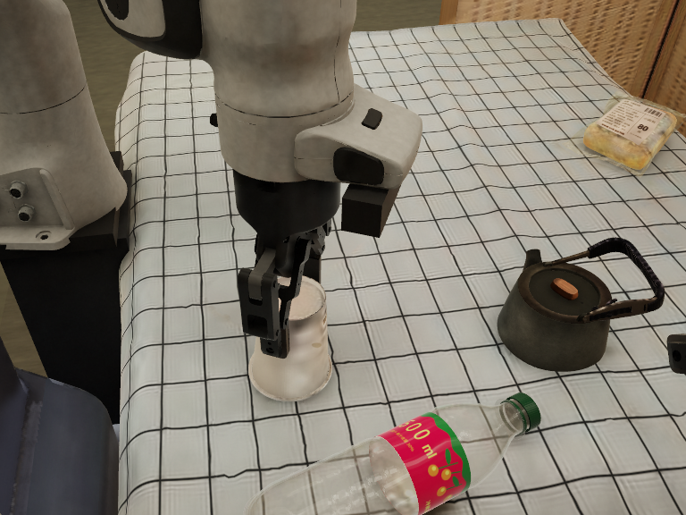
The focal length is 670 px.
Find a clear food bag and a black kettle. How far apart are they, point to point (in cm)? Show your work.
Clear food bag: at (636, 135), depth ≈ 81.7 cm
Black kettle: at (565, 342), depth ≈ 56.4 cm
Gap in the image plane ≈ 29.0 cm
Depth gap = 81.7 - 56.4 = 25.3 cm
Straight-line distance = √(gap in the image plane² + depth gap²) = √(29.0² + 25.3²) = 38.5 cm
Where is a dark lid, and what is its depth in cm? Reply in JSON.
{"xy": [555, 285], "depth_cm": 58.2}
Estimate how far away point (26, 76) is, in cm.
62.3
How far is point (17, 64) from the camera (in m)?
0.613
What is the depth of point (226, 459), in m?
0.526
